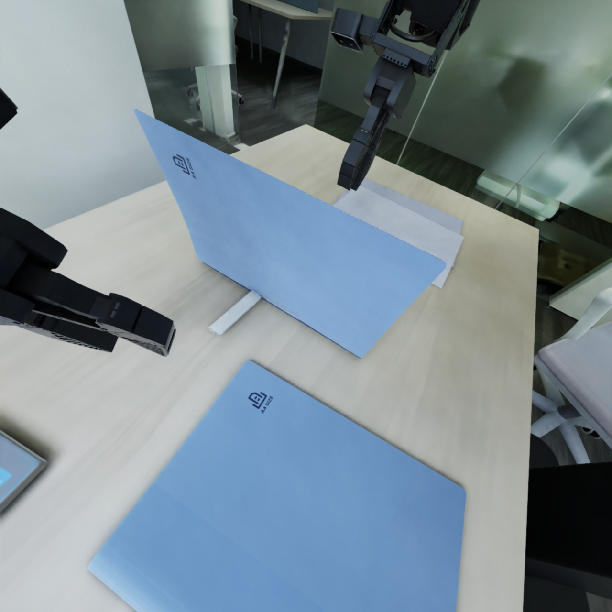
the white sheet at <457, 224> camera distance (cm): 65
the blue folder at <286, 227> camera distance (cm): 25
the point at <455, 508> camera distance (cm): 29
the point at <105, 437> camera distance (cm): 28
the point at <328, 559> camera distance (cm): 25
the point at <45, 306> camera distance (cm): 17
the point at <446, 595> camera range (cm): 24
